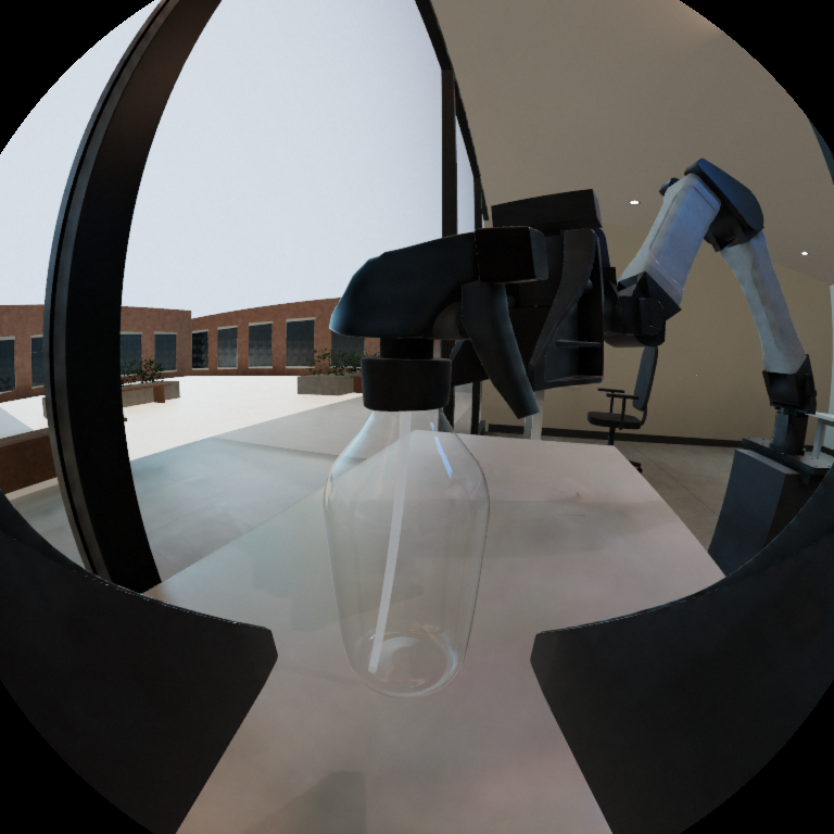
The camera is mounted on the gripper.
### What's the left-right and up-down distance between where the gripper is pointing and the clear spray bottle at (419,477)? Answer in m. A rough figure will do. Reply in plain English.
The move is 0.00 meters to the right and 0.04 meters up.

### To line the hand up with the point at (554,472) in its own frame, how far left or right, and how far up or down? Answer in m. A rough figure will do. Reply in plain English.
To line the gripper up with the point at (554,472) in its own frame, it should move 0.20 meters to the right and 0.04 meters down.

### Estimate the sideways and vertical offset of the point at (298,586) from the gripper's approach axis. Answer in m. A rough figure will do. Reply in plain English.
The sideways and vertical offset from the gripper's axis to the point at (298,586) is 0.08 meters to the left and 0.06 meters down.

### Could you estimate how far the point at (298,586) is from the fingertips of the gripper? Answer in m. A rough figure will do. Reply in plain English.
0.15 meters.

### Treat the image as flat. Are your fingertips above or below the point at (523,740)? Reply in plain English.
The fingertips appear above the point at (523,740) in the image.

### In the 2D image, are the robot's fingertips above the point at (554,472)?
No.

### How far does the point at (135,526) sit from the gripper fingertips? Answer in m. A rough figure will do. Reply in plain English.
Distance is 0.24 meters.

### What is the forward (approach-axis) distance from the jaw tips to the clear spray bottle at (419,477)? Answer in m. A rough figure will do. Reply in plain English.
The clear spray bottle at (419,477): 0.03 meters.

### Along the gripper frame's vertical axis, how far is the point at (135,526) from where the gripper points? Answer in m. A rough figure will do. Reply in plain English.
The up/down move of the end effector in its own frame that lines it up with the point at (135,526) is 0.03 meters down.

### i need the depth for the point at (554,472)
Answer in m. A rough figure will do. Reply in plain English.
Somewhere near 0.45 meters.

